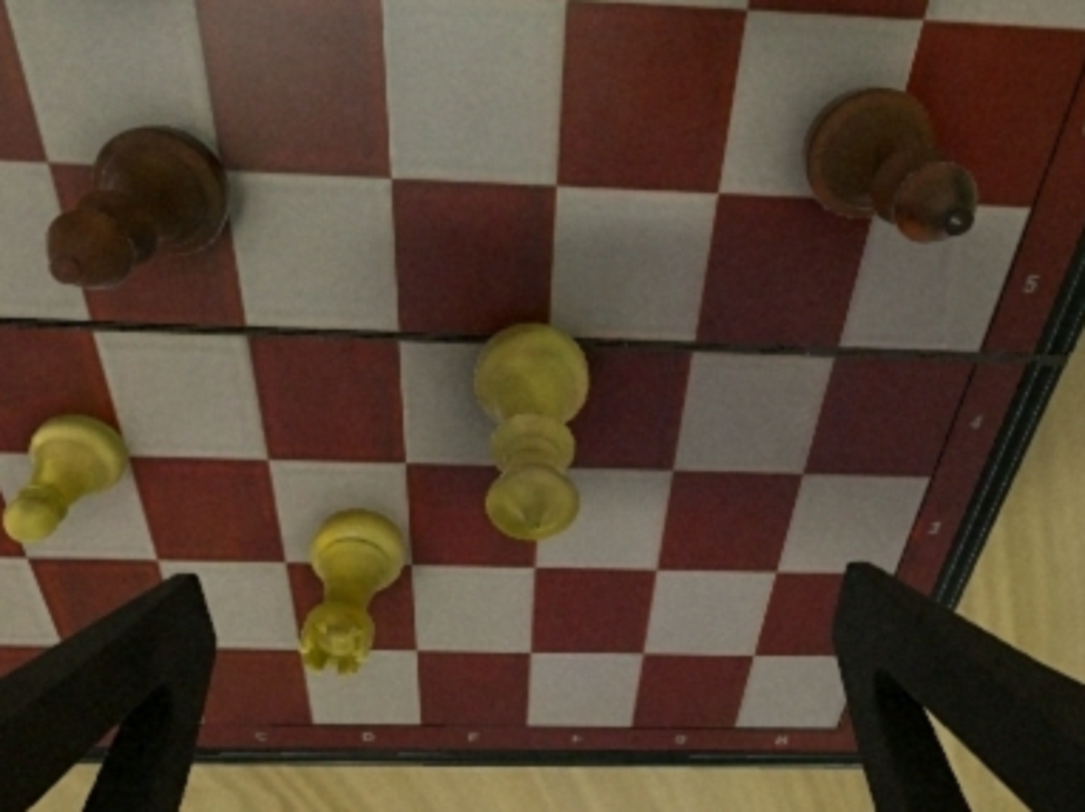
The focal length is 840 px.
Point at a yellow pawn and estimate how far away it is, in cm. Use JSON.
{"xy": [72, 450], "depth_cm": 19.8}
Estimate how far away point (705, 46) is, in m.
0.164
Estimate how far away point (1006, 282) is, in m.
0.193
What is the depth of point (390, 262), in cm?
18.6
